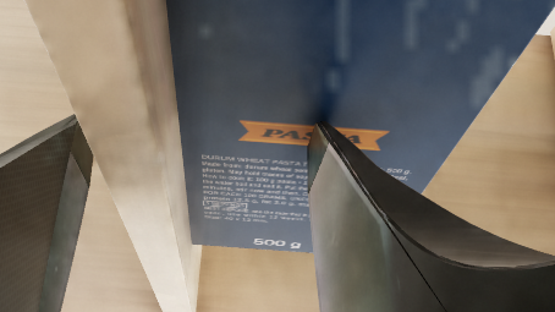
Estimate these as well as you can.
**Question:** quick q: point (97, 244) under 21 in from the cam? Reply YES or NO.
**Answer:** YES

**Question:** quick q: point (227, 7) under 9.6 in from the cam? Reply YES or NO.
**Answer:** YES

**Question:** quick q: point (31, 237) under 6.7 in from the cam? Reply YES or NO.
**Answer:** YES

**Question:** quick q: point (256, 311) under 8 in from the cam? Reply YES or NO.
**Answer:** NO

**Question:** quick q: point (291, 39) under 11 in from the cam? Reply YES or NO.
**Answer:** YES

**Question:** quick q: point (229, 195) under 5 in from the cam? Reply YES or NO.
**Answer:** NO

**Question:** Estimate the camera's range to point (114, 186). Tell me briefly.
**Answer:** Seen from the camera, point (114, 186) lies at a depth of 5.2 in.

